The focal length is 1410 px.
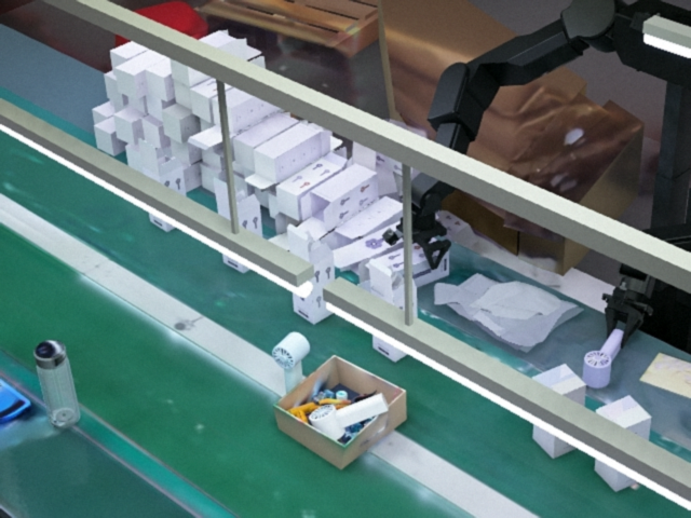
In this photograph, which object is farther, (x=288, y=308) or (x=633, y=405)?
(x=288, y=308)

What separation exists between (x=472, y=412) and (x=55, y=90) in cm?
183.7

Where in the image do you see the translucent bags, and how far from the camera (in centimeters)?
(536,298), 313.0 centimeters

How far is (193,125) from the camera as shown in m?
3.573

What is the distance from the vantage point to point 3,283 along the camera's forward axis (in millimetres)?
3363

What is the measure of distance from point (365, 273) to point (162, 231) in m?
0.568

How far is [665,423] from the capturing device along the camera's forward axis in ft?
9.403

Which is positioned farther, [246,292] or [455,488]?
[246,292]

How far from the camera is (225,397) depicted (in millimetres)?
2992

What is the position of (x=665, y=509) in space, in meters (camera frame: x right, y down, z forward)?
(0.607, 0.476, 2.676)

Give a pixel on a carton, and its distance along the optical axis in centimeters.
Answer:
(272, 155), 336.5 centimeters

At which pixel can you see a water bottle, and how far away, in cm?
(57, 403), 287.9 cm

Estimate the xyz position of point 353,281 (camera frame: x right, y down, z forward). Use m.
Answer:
(0.019, 0.052, 3.306)

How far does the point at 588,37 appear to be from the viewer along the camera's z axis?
10.111 feet

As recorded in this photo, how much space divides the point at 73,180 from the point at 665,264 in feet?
8.010

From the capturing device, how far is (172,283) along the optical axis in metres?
3.335

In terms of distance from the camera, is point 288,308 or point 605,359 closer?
point 605,359

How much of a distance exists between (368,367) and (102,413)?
576 mm

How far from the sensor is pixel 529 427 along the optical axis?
2878 mm

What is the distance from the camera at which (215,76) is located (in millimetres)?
1981
